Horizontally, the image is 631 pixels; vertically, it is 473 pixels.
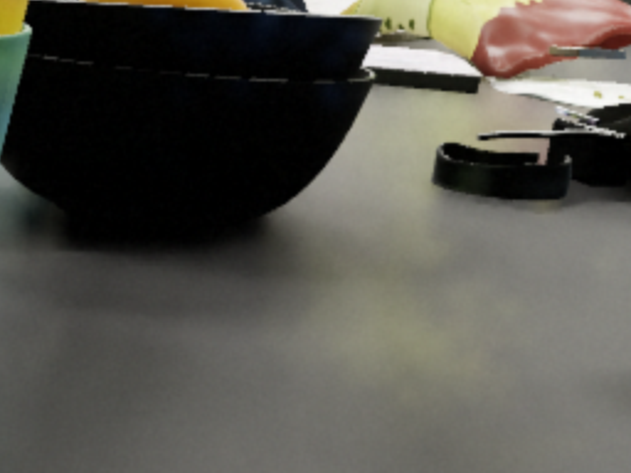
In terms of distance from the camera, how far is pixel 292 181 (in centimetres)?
56.4

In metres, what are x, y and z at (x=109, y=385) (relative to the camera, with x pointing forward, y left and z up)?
(0.380, 0.053, -0.038)

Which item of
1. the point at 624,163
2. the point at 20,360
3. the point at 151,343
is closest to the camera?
the point at 20,360

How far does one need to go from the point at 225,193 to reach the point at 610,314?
14.2cm

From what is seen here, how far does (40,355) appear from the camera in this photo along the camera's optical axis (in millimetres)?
397

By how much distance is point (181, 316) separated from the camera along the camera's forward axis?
451 mm

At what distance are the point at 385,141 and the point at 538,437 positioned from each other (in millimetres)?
503

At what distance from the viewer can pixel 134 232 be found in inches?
21.97

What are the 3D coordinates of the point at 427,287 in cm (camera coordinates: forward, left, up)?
(52.5, -3.9, -1.7)

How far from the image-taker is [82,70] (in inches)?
19.85

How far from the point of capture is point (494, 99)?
1.164 meters

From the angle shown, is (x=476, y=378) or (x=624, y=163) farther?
(x=624, y=163)

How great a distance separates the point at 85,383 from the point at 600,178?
0.455m

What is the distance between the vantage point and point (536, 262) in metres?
0.585

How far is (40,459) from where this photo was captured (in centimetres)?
32.5

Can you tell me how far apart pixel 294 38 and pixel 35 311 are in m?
0.146

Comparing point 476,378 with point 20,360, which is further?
point 476,378

